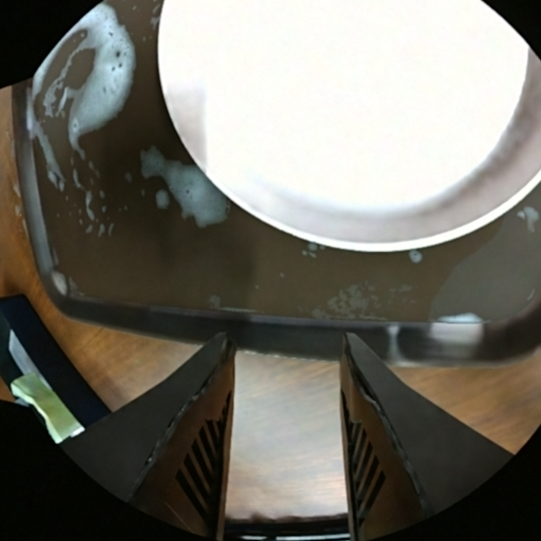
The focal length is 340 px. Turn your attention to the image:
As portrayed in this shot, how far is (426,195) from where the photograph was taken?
129mm

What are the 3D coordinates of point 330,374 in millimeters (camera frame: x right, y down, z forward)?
(36, 64, 200)

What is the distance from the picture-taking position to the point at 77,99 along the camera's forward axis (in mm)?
207

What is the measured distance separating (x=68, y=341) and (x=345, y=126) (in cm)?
34.1

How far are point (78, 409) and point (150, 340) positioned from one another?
0.468ft

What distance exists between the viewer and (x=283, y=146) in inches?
5.84

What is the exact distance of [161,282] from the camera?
0.23 m

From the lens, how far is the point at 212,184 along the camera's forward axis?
7.27 inches

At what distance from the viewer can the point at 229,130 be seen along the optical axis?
0.16 meters

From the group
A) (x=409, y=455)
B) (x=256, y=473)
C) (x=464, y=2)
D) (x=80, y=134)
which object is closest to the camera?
(x=409, y=455)

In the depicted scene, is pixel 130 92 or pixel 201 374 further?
pixel 130 92

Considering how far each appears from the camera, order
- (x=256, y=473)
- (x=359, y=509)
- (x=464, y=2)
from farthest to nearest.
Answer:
(x=256, y=473) > (x=464, y=2) > (x=359, y=509)

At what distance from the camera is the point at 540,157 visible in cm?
9.1

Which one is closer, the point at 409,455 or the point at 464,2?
the point at 409,455

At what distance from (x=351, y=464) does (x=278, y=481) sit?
8.75 inches

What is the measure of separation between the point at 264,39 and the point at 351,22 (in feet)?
0.14

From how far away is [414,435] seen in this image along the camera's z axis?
0.155ft

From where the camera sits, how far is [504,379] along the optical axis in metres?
0.16

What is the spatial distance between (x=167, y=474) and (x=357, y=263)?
0.14m

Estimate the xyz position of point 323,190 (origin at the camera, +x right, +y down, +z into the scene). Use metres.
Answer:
(0.024, -0.036, 0.148)

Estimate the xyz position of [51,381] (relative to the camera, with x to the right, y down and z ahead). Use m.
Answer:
(-0.227, 0.118, 0.293)

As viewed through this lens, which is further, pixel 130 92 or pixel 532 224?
pixel 130 92

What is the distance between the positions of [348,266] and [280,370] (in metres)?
0.09
